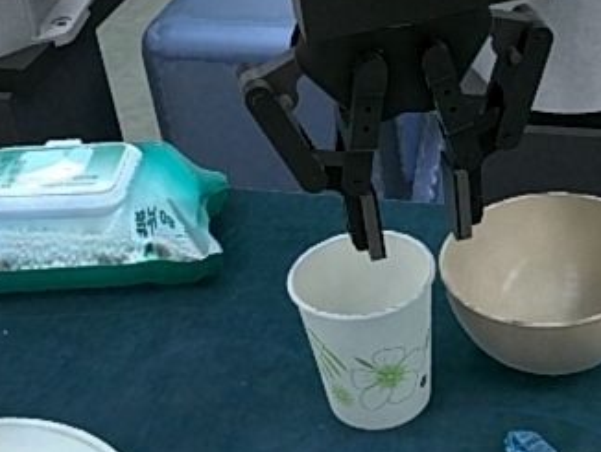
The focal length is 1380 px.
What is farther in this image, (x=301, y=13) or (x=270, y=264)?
(x=270, y=264)

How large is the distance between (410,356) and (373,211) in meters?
0.110

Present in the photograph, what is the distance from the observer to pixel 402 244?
707 mm

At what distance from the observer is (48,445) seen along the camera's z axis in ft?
2.320

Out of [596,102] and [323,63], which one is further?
[596,102]

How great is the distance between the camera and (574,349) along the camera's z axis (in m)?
0.678

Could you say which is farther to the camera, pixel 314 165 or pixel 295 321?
pixel 295 321

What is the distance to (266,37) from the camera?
1.044m

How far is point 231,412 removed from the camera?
73.7 centimetres

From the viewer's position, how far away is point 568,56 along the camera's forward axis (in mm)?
891

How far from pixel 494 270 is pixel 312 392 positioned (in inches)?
4.79

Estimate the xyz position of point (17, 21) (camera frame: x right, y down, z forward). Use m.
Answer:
(-0.219, -0.159, 1.086)

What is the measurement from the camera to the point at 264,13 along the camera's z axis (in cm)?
106.2

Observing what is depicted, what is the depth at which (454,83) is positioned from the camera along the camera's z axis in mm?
569

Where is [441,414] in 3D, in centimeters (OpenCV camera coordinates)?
(7.3, 9.7, 71.0)

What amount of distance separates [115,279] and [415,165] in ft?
1.137

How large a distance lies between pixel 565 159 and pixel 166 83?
334mm
